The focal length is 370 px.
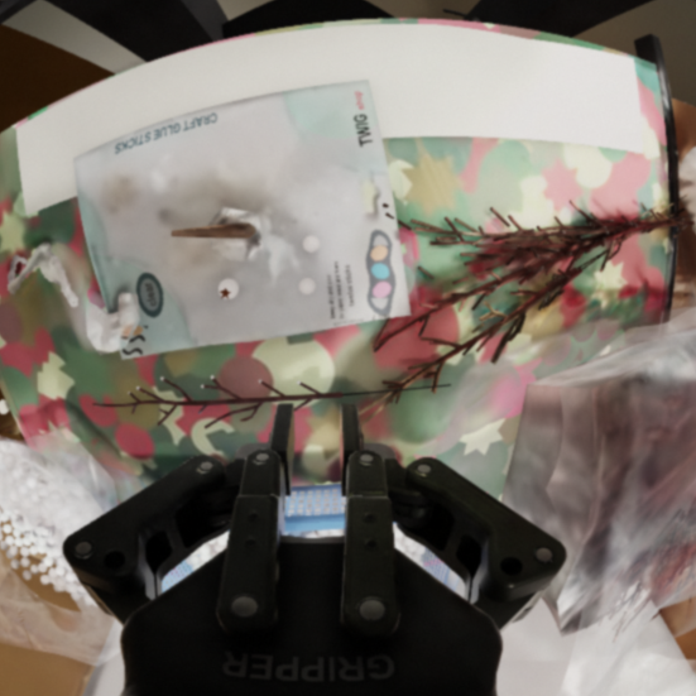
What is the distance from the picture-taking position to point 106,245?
0.199 metres

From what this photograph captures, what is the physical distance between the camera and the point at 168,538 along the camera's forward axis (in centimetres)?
9.0

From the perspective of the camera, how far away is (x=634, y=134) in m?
0.188

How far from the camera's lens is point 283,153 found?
0.611ft

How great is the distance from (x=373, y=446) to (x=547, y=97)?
0.240 m

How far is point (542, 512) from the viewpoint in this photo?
20.7 centimetres

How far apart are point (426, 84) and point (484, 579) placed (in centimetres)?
23.5

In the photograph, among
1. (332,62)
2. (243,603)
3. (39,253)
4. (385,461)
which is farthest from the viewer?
(39,253)

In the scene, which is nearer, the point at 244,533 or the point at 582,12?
the point at 244,533

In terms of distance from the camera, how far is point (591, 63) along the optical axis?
0.545 feet

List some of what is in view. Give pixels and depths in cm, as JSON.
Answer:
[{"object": "flat rectangular glue packaging", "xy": [124, 186], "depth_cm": 18.0}, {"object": "brown twigs", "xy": [566, 252], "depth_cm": 20.9}, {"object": "brown twig", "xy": [274, 398], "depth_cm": 24.3}, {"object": "long white rectangular strip", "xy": [412, 94], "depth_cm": 17.8}]

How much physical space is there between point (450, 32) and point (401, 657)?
0.280m

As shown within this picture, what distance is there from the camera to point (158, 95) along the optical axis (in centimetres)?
16.4

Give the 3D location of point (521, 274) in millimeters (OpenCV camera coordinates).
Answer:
(112, -46, 216)

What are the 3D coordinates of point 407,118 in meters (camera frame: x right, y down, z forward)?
(0.037, -0.133, 0.184)

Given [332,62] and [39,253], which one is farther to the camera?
[39,253]

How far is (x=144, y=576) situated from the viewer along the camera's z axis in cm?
7.1

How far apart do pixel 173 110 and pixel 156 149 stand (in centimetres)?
2.7
